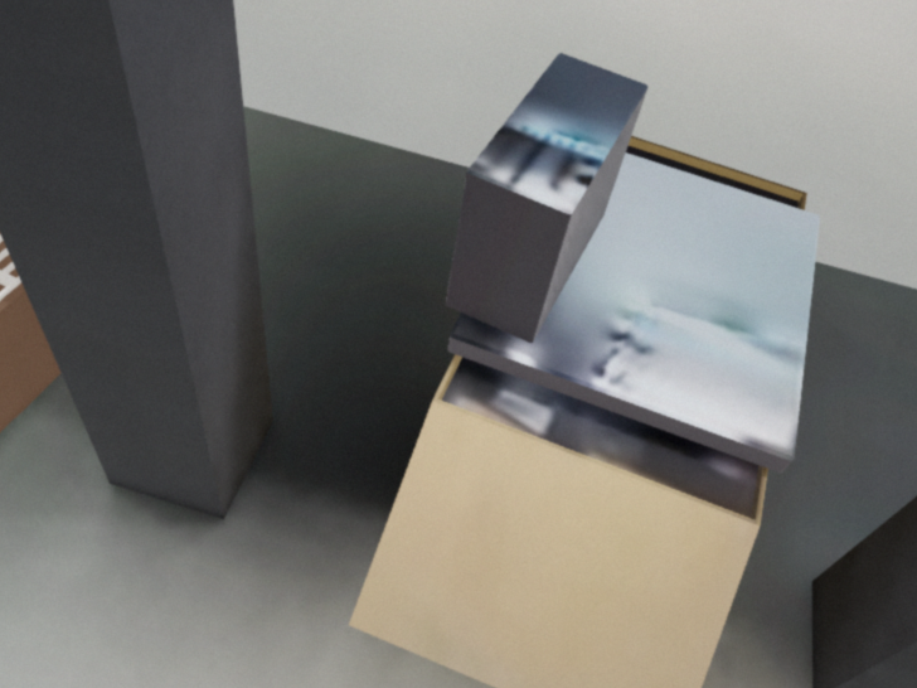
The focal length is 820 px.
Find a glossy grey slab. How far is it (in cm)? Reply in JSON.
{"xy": [716, 287], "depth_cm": 82.5}
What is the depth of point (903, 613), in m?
0.764
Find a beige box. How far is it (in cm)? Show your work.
Position in the image: (537, 563)
Edges: (396, 495), (726, 618)
Apparent size = √((726 - 396)² + (618 - 495)²) = 352 px
Actual size ≈ 29.9 cm
Depth = focal length × actual size / apparent size = 820 × 29.9 / 352 = 69.7 cm
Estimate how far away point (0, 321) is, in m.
0.893
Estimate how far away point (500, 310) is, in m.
0.735
